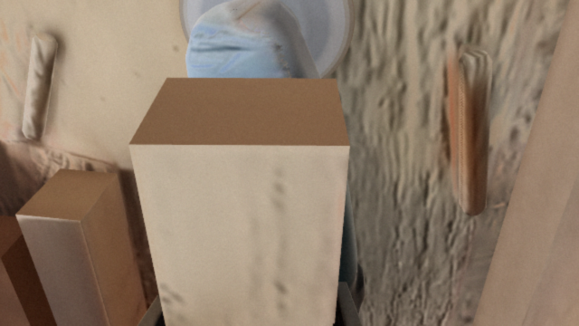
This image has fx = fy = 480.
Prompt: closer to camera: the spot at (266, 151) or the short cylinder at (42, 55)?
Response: The spot at (266, 151) is closest.

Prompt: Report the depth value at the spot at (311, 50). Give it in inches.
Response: The camera is 10.2 inches from the spot at (311, 50).

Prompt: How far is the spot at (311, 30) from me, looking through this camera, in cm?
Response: Roughly 25.0 centimeters from the viewpoint.

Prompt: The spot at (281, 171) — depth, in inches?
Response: Approximately 4.6 inches.

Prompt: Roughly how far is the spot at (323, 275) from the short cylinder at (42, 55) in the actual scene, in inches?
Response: Straight line: 9.2 inches.

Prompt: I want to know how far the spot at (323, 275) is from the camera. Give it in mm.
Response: 137 millimeters or so.

